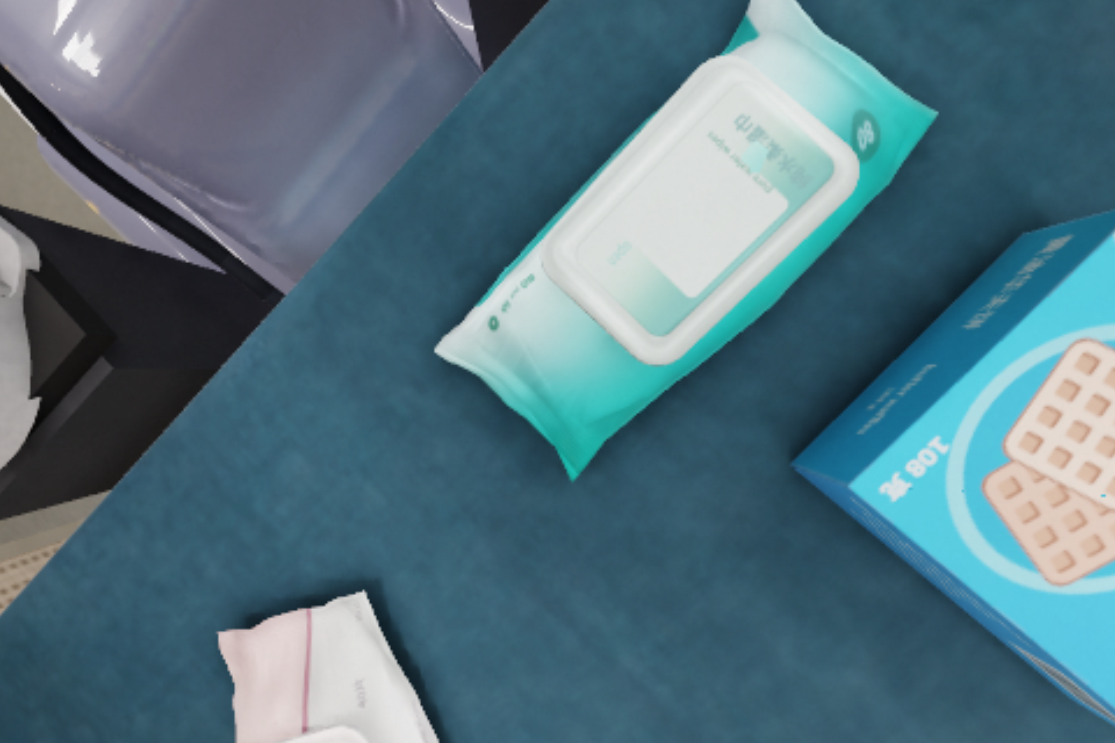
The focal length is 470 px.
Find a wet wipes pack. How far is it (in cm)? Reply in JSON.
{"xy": [602, 268], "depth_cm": 17.7}
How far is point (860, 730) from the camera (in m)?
0.229
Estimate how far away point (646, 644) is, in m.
0.239
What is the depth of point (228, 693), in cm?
26.8
